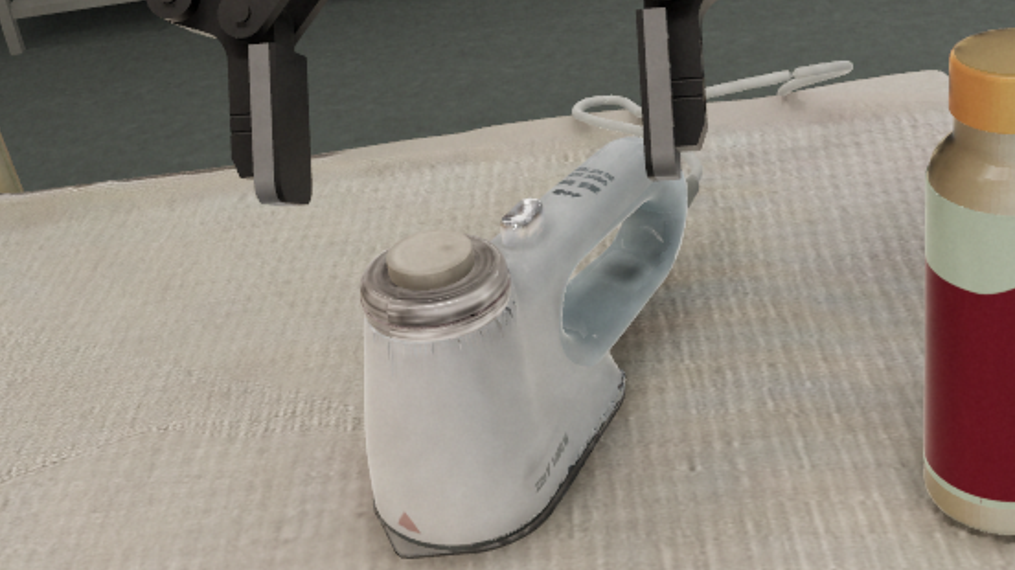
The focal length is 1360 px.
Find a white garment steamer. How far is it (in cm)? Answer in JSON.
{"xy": [467, 410], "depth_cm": 47.1}
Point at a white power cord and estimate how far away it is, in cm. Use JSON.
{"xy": [775, 78], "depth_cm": 68.8}
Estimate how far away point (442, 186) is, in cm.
75.3
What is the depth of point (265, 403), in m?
0.593
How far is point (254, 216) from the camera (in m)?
0.751
